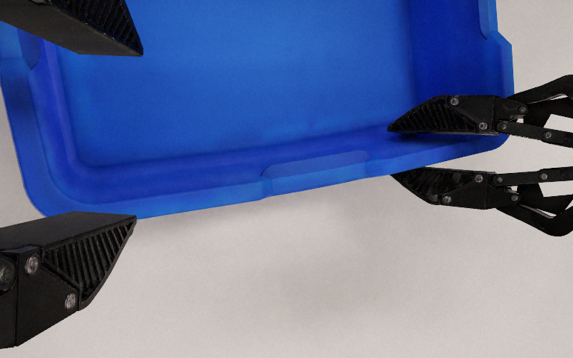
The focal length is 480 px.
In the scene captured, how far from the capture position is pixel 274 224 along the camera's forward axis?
0.363 meters

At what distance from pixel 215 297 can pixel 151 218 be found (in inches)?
2.99

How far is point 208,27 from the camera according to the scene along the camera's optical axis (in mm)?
326

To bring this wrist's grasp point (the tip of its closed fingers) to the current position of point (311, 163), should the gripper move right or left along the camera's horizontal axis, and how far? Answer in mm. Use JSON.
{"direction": "right", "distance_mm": 84}

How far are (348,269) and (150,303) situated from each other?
0.525 ft

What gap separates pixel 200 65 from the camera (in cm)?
32.5

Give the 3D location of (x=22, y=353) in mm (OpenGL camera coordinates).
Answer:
(-165, -109, -297)

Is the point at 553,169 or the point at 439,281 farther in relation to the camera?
the point at 439,281

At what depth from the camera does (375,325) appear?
409mm

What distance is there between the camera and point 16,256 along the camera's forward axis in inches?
4.62

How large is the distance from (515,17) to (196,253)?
368 mm

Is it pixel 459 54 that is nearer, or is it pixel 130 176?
pixel 130 176

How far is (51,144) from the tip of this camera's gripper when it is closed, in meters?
0.063

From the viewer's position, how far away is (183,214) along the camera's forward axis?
33.3 centimetres

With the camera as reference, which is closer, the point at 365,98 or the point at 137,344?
the point at 137,344

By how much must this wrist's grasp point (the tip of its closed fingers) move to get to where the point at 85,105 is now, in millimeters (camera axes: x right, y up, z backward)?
(-56, 28, -103)

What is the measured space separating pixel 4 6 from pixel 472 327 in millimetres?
457

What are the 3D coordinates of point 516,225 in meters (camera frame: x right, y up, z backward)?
(0.229, -0.046, -0.472)

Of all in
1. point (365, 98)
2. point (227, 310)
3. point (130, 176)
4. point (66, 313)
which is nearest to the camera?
point (66, 313)

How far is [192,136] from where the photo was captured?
32.5 centimetres

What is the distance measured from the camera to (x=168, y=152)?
31.9 centimetres

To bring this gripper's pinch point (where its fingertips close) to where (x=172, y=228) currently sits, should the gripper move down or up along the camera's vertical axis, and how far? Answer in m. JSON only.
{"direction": "down", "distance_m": 0.052}

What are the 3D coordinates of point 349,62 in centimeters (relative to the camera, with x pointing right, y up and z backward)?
(4.9, 9.2, -37.3)

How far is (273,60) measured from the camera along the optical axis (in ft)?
1.138

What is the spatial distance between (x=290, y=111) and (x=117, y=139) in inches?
4.89

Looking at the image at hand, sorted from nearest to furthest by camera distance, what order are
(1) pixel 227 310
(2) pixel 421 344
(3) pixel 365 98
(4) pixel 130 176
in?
(4) pixel 130 176 → (1) pixel 227 310 → (3) pixel 365 98 → (2) pixel 421 344

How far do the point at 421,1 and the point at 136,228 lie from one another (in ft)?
0.914
